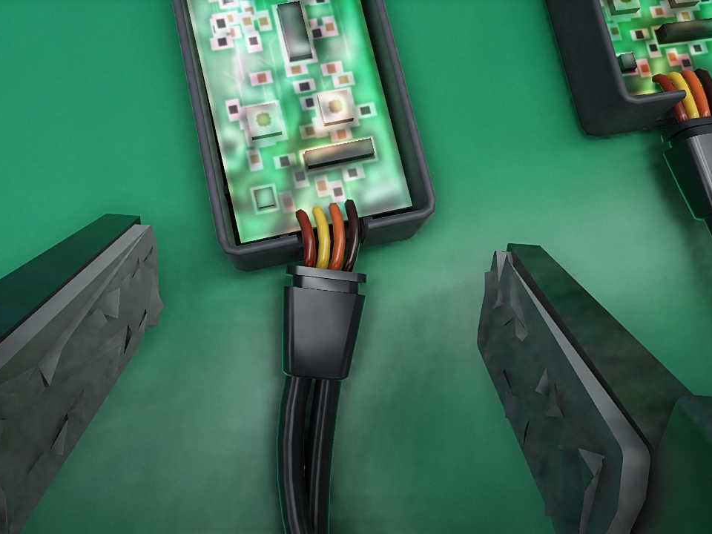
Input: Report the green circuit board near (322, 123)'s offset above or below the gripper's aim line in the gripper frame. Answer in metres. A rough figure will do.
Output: 0.02 up
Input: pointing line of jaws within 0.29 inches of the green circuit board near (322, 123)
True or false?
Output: false
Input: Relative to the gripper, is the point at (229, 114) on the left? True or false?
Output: true
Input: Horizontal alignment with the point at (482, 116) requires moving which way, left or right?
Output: right
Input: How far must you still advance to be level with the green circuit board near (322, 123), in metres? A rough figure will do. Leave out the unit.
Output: 0.03
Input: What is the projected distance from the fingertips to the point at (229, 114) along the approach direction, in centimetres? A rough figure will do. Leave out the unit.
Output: 3
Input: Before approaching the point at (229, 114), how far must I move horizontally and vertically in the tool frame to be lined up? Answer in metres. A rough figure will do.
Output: 0.02 left, 0.02 up
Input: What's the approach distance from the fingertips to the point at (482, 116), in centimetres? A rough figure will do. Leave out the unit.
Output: 4
